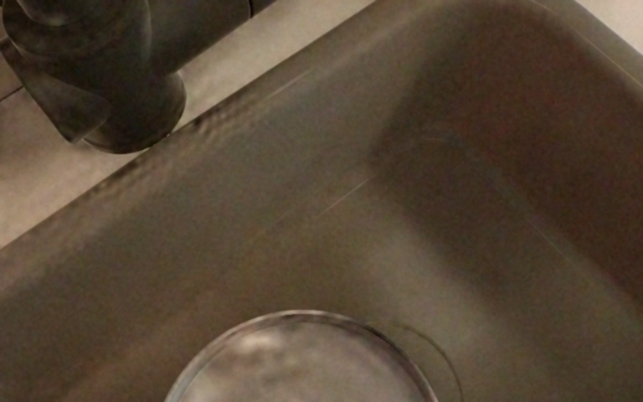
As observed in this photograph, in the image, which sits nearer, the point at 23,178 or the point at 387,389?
the point at 387,389

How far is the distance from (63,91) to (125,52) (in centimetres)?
1.9

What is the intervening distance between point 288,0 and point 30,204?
0.10 metres

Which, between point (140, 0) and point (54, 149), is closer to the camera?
point (140, 0)

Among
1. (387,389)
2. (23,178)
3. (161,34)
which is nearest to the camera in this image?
(387,389)

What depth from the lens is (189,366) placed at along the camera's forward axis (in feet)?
0.58

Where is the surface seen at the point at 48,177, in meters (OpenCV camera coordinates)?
(-0.080, -0.007, 0.222)

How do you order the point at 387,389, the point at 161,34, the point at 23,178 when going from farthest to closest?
the point at 23,178
the point at 161,34
the point at 387,389

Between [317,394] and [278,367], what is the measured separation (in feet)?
0.04

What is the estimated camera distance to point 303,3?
0.24 metres

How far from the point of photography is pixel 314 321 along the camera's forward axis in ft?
0.60

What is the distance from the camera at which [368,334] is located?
0.588ft

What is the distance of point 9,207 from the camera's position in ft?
0.72

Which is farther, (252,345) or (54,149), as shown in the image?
(54,149)

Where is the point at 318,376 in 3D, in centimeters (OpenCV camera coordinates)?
(-0.1, 4.1, 17.9)

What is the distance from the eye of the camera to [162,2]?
196 millimetres

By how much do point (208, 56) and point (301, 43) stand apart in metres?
0.03

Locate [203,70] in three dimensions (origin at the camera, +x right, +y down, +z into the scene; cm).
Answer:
(-3.6, -4.0, 23.4)

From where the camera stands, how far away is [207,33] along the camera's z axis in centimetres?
20.6

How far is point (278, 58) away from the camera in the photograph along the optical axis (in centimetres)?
23.4

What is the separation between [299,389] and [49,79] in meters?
0.10

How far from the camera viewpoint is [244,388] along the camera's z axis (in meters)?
0.18

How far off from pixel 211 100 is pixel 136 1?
0.05m
